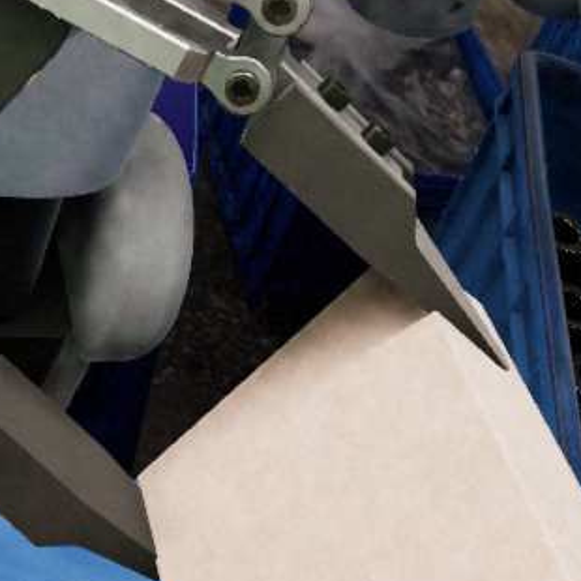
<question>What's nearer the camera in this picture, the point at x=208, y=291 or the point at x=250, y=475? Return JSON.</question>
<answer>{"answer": "point at x=250, y=475"}</answer>
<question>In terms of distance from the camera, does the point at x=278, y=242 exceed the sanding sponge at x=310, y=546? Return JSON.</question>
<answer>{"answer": true}</answer>
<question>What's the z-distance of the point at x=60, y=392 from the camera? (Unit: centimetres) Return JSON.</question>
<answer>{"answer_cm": 82.4}</answer>
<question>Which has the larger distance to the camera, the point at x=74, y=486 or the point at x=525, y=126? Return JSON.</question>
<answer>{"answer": "point at x=525, y=126"}</answer>
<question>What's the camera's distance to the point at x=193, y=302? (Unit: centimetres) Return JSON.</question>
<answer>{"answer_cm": 216.0}</answer>
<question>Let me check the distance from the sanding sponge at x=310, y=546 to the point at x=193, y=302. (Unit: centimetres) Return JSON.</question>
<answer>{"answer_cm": 194.1}</answer>
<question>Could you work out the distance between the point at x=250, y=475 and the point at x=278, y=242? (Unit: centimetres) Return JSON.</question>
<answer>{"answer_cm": 189.6}</answer>
